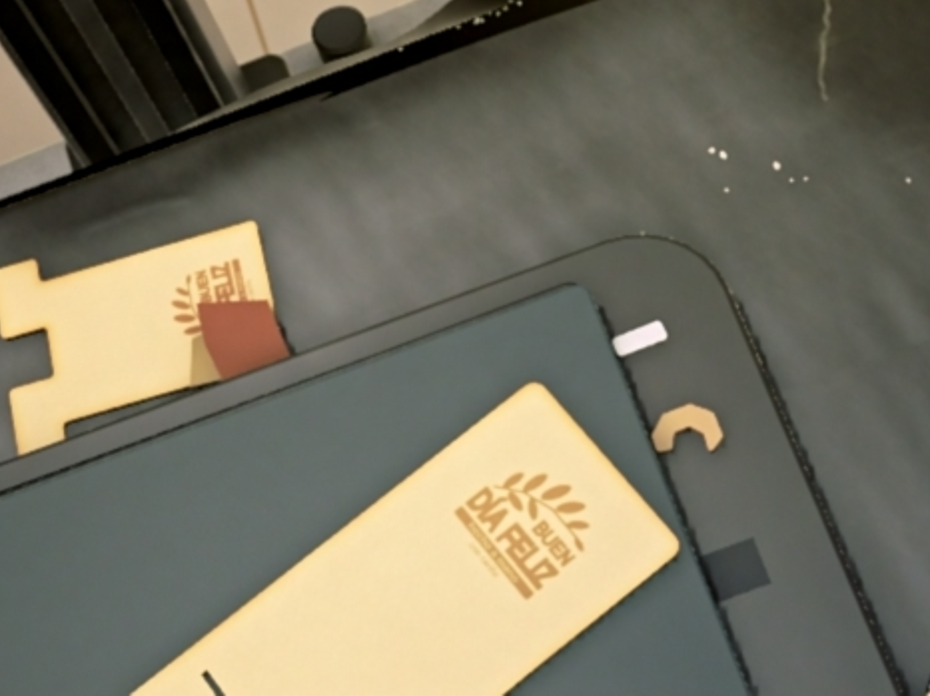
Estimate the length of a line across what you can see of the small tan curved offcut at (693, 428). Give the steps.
Real size ≈ 2.4 cm
Endpoints: (654, 430), (719, 427)
Apparent size = √((719 - 654)² + (430 - 427)²) = 65 px
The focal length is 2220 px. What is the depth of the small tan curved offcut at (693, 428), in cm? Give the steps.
Depth = focal length × real size / apparent size = 2220 × 2.4 / 65 = 82.0 cm
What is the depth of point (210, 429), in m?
0.821
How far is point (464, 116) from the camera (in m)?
0.903
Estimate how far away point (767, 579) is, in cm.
77.6
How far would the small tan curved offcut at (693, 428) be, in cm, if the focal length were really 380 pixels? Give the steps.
Depth = focal length × real size / apparent size = 380 × 2.4 / 65 = 14.0 cm
